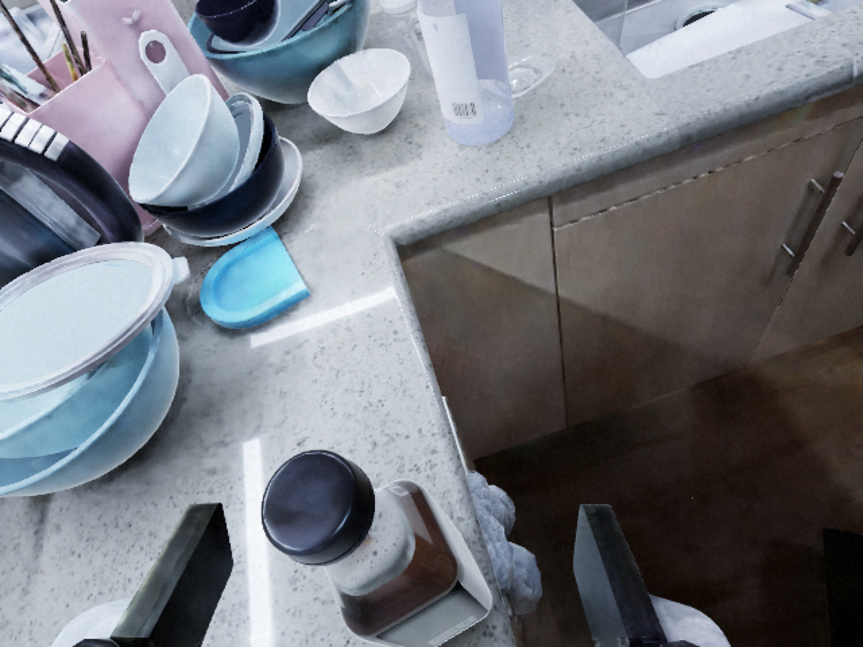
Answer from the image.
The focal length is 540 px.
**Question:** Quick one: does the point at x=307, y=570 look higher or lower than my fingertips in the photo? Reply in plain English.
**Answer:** The point at x=307, y=570 is lower in the photo.

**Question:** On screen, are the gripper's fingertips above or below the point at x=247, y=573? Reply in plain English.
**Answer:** The gripper's fingertips appear above the point at x=247, y=573 in the frame.

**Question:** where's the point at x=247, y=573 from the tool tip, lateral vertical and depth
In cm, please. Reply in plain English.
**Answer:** 13.2 centimeters left, 23.0 centimeters down and 19.2 centimeters forward in the gripper frame.

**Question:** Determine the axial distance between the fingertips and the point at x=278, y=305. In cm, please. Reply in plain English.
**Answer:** 38.9 centimeters forward.

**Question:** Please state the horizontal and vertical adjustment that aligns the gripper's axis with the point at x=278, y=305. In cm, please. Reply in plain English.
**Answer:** The alignment correction needed for the point at x=278, y=305 in the end effector's frame is 14.4 centimeters left and 8.5 centimeters down.

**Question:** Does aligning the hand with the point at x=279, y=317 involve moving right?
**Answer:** no

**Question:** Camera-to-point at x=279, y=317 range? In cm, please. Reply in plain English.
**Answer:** The camera is 54.7 centimeters from the point at x=279, y=317.

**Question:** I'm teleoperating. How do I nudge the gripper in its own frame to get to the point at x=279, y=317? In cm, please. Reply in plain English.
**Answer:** Using the gripper's own axes, the move from the fingertips to the point at x=279, y=317 is 14.5 centimeters left, 9.9 centimeters down and 39.2 centimeters forward.

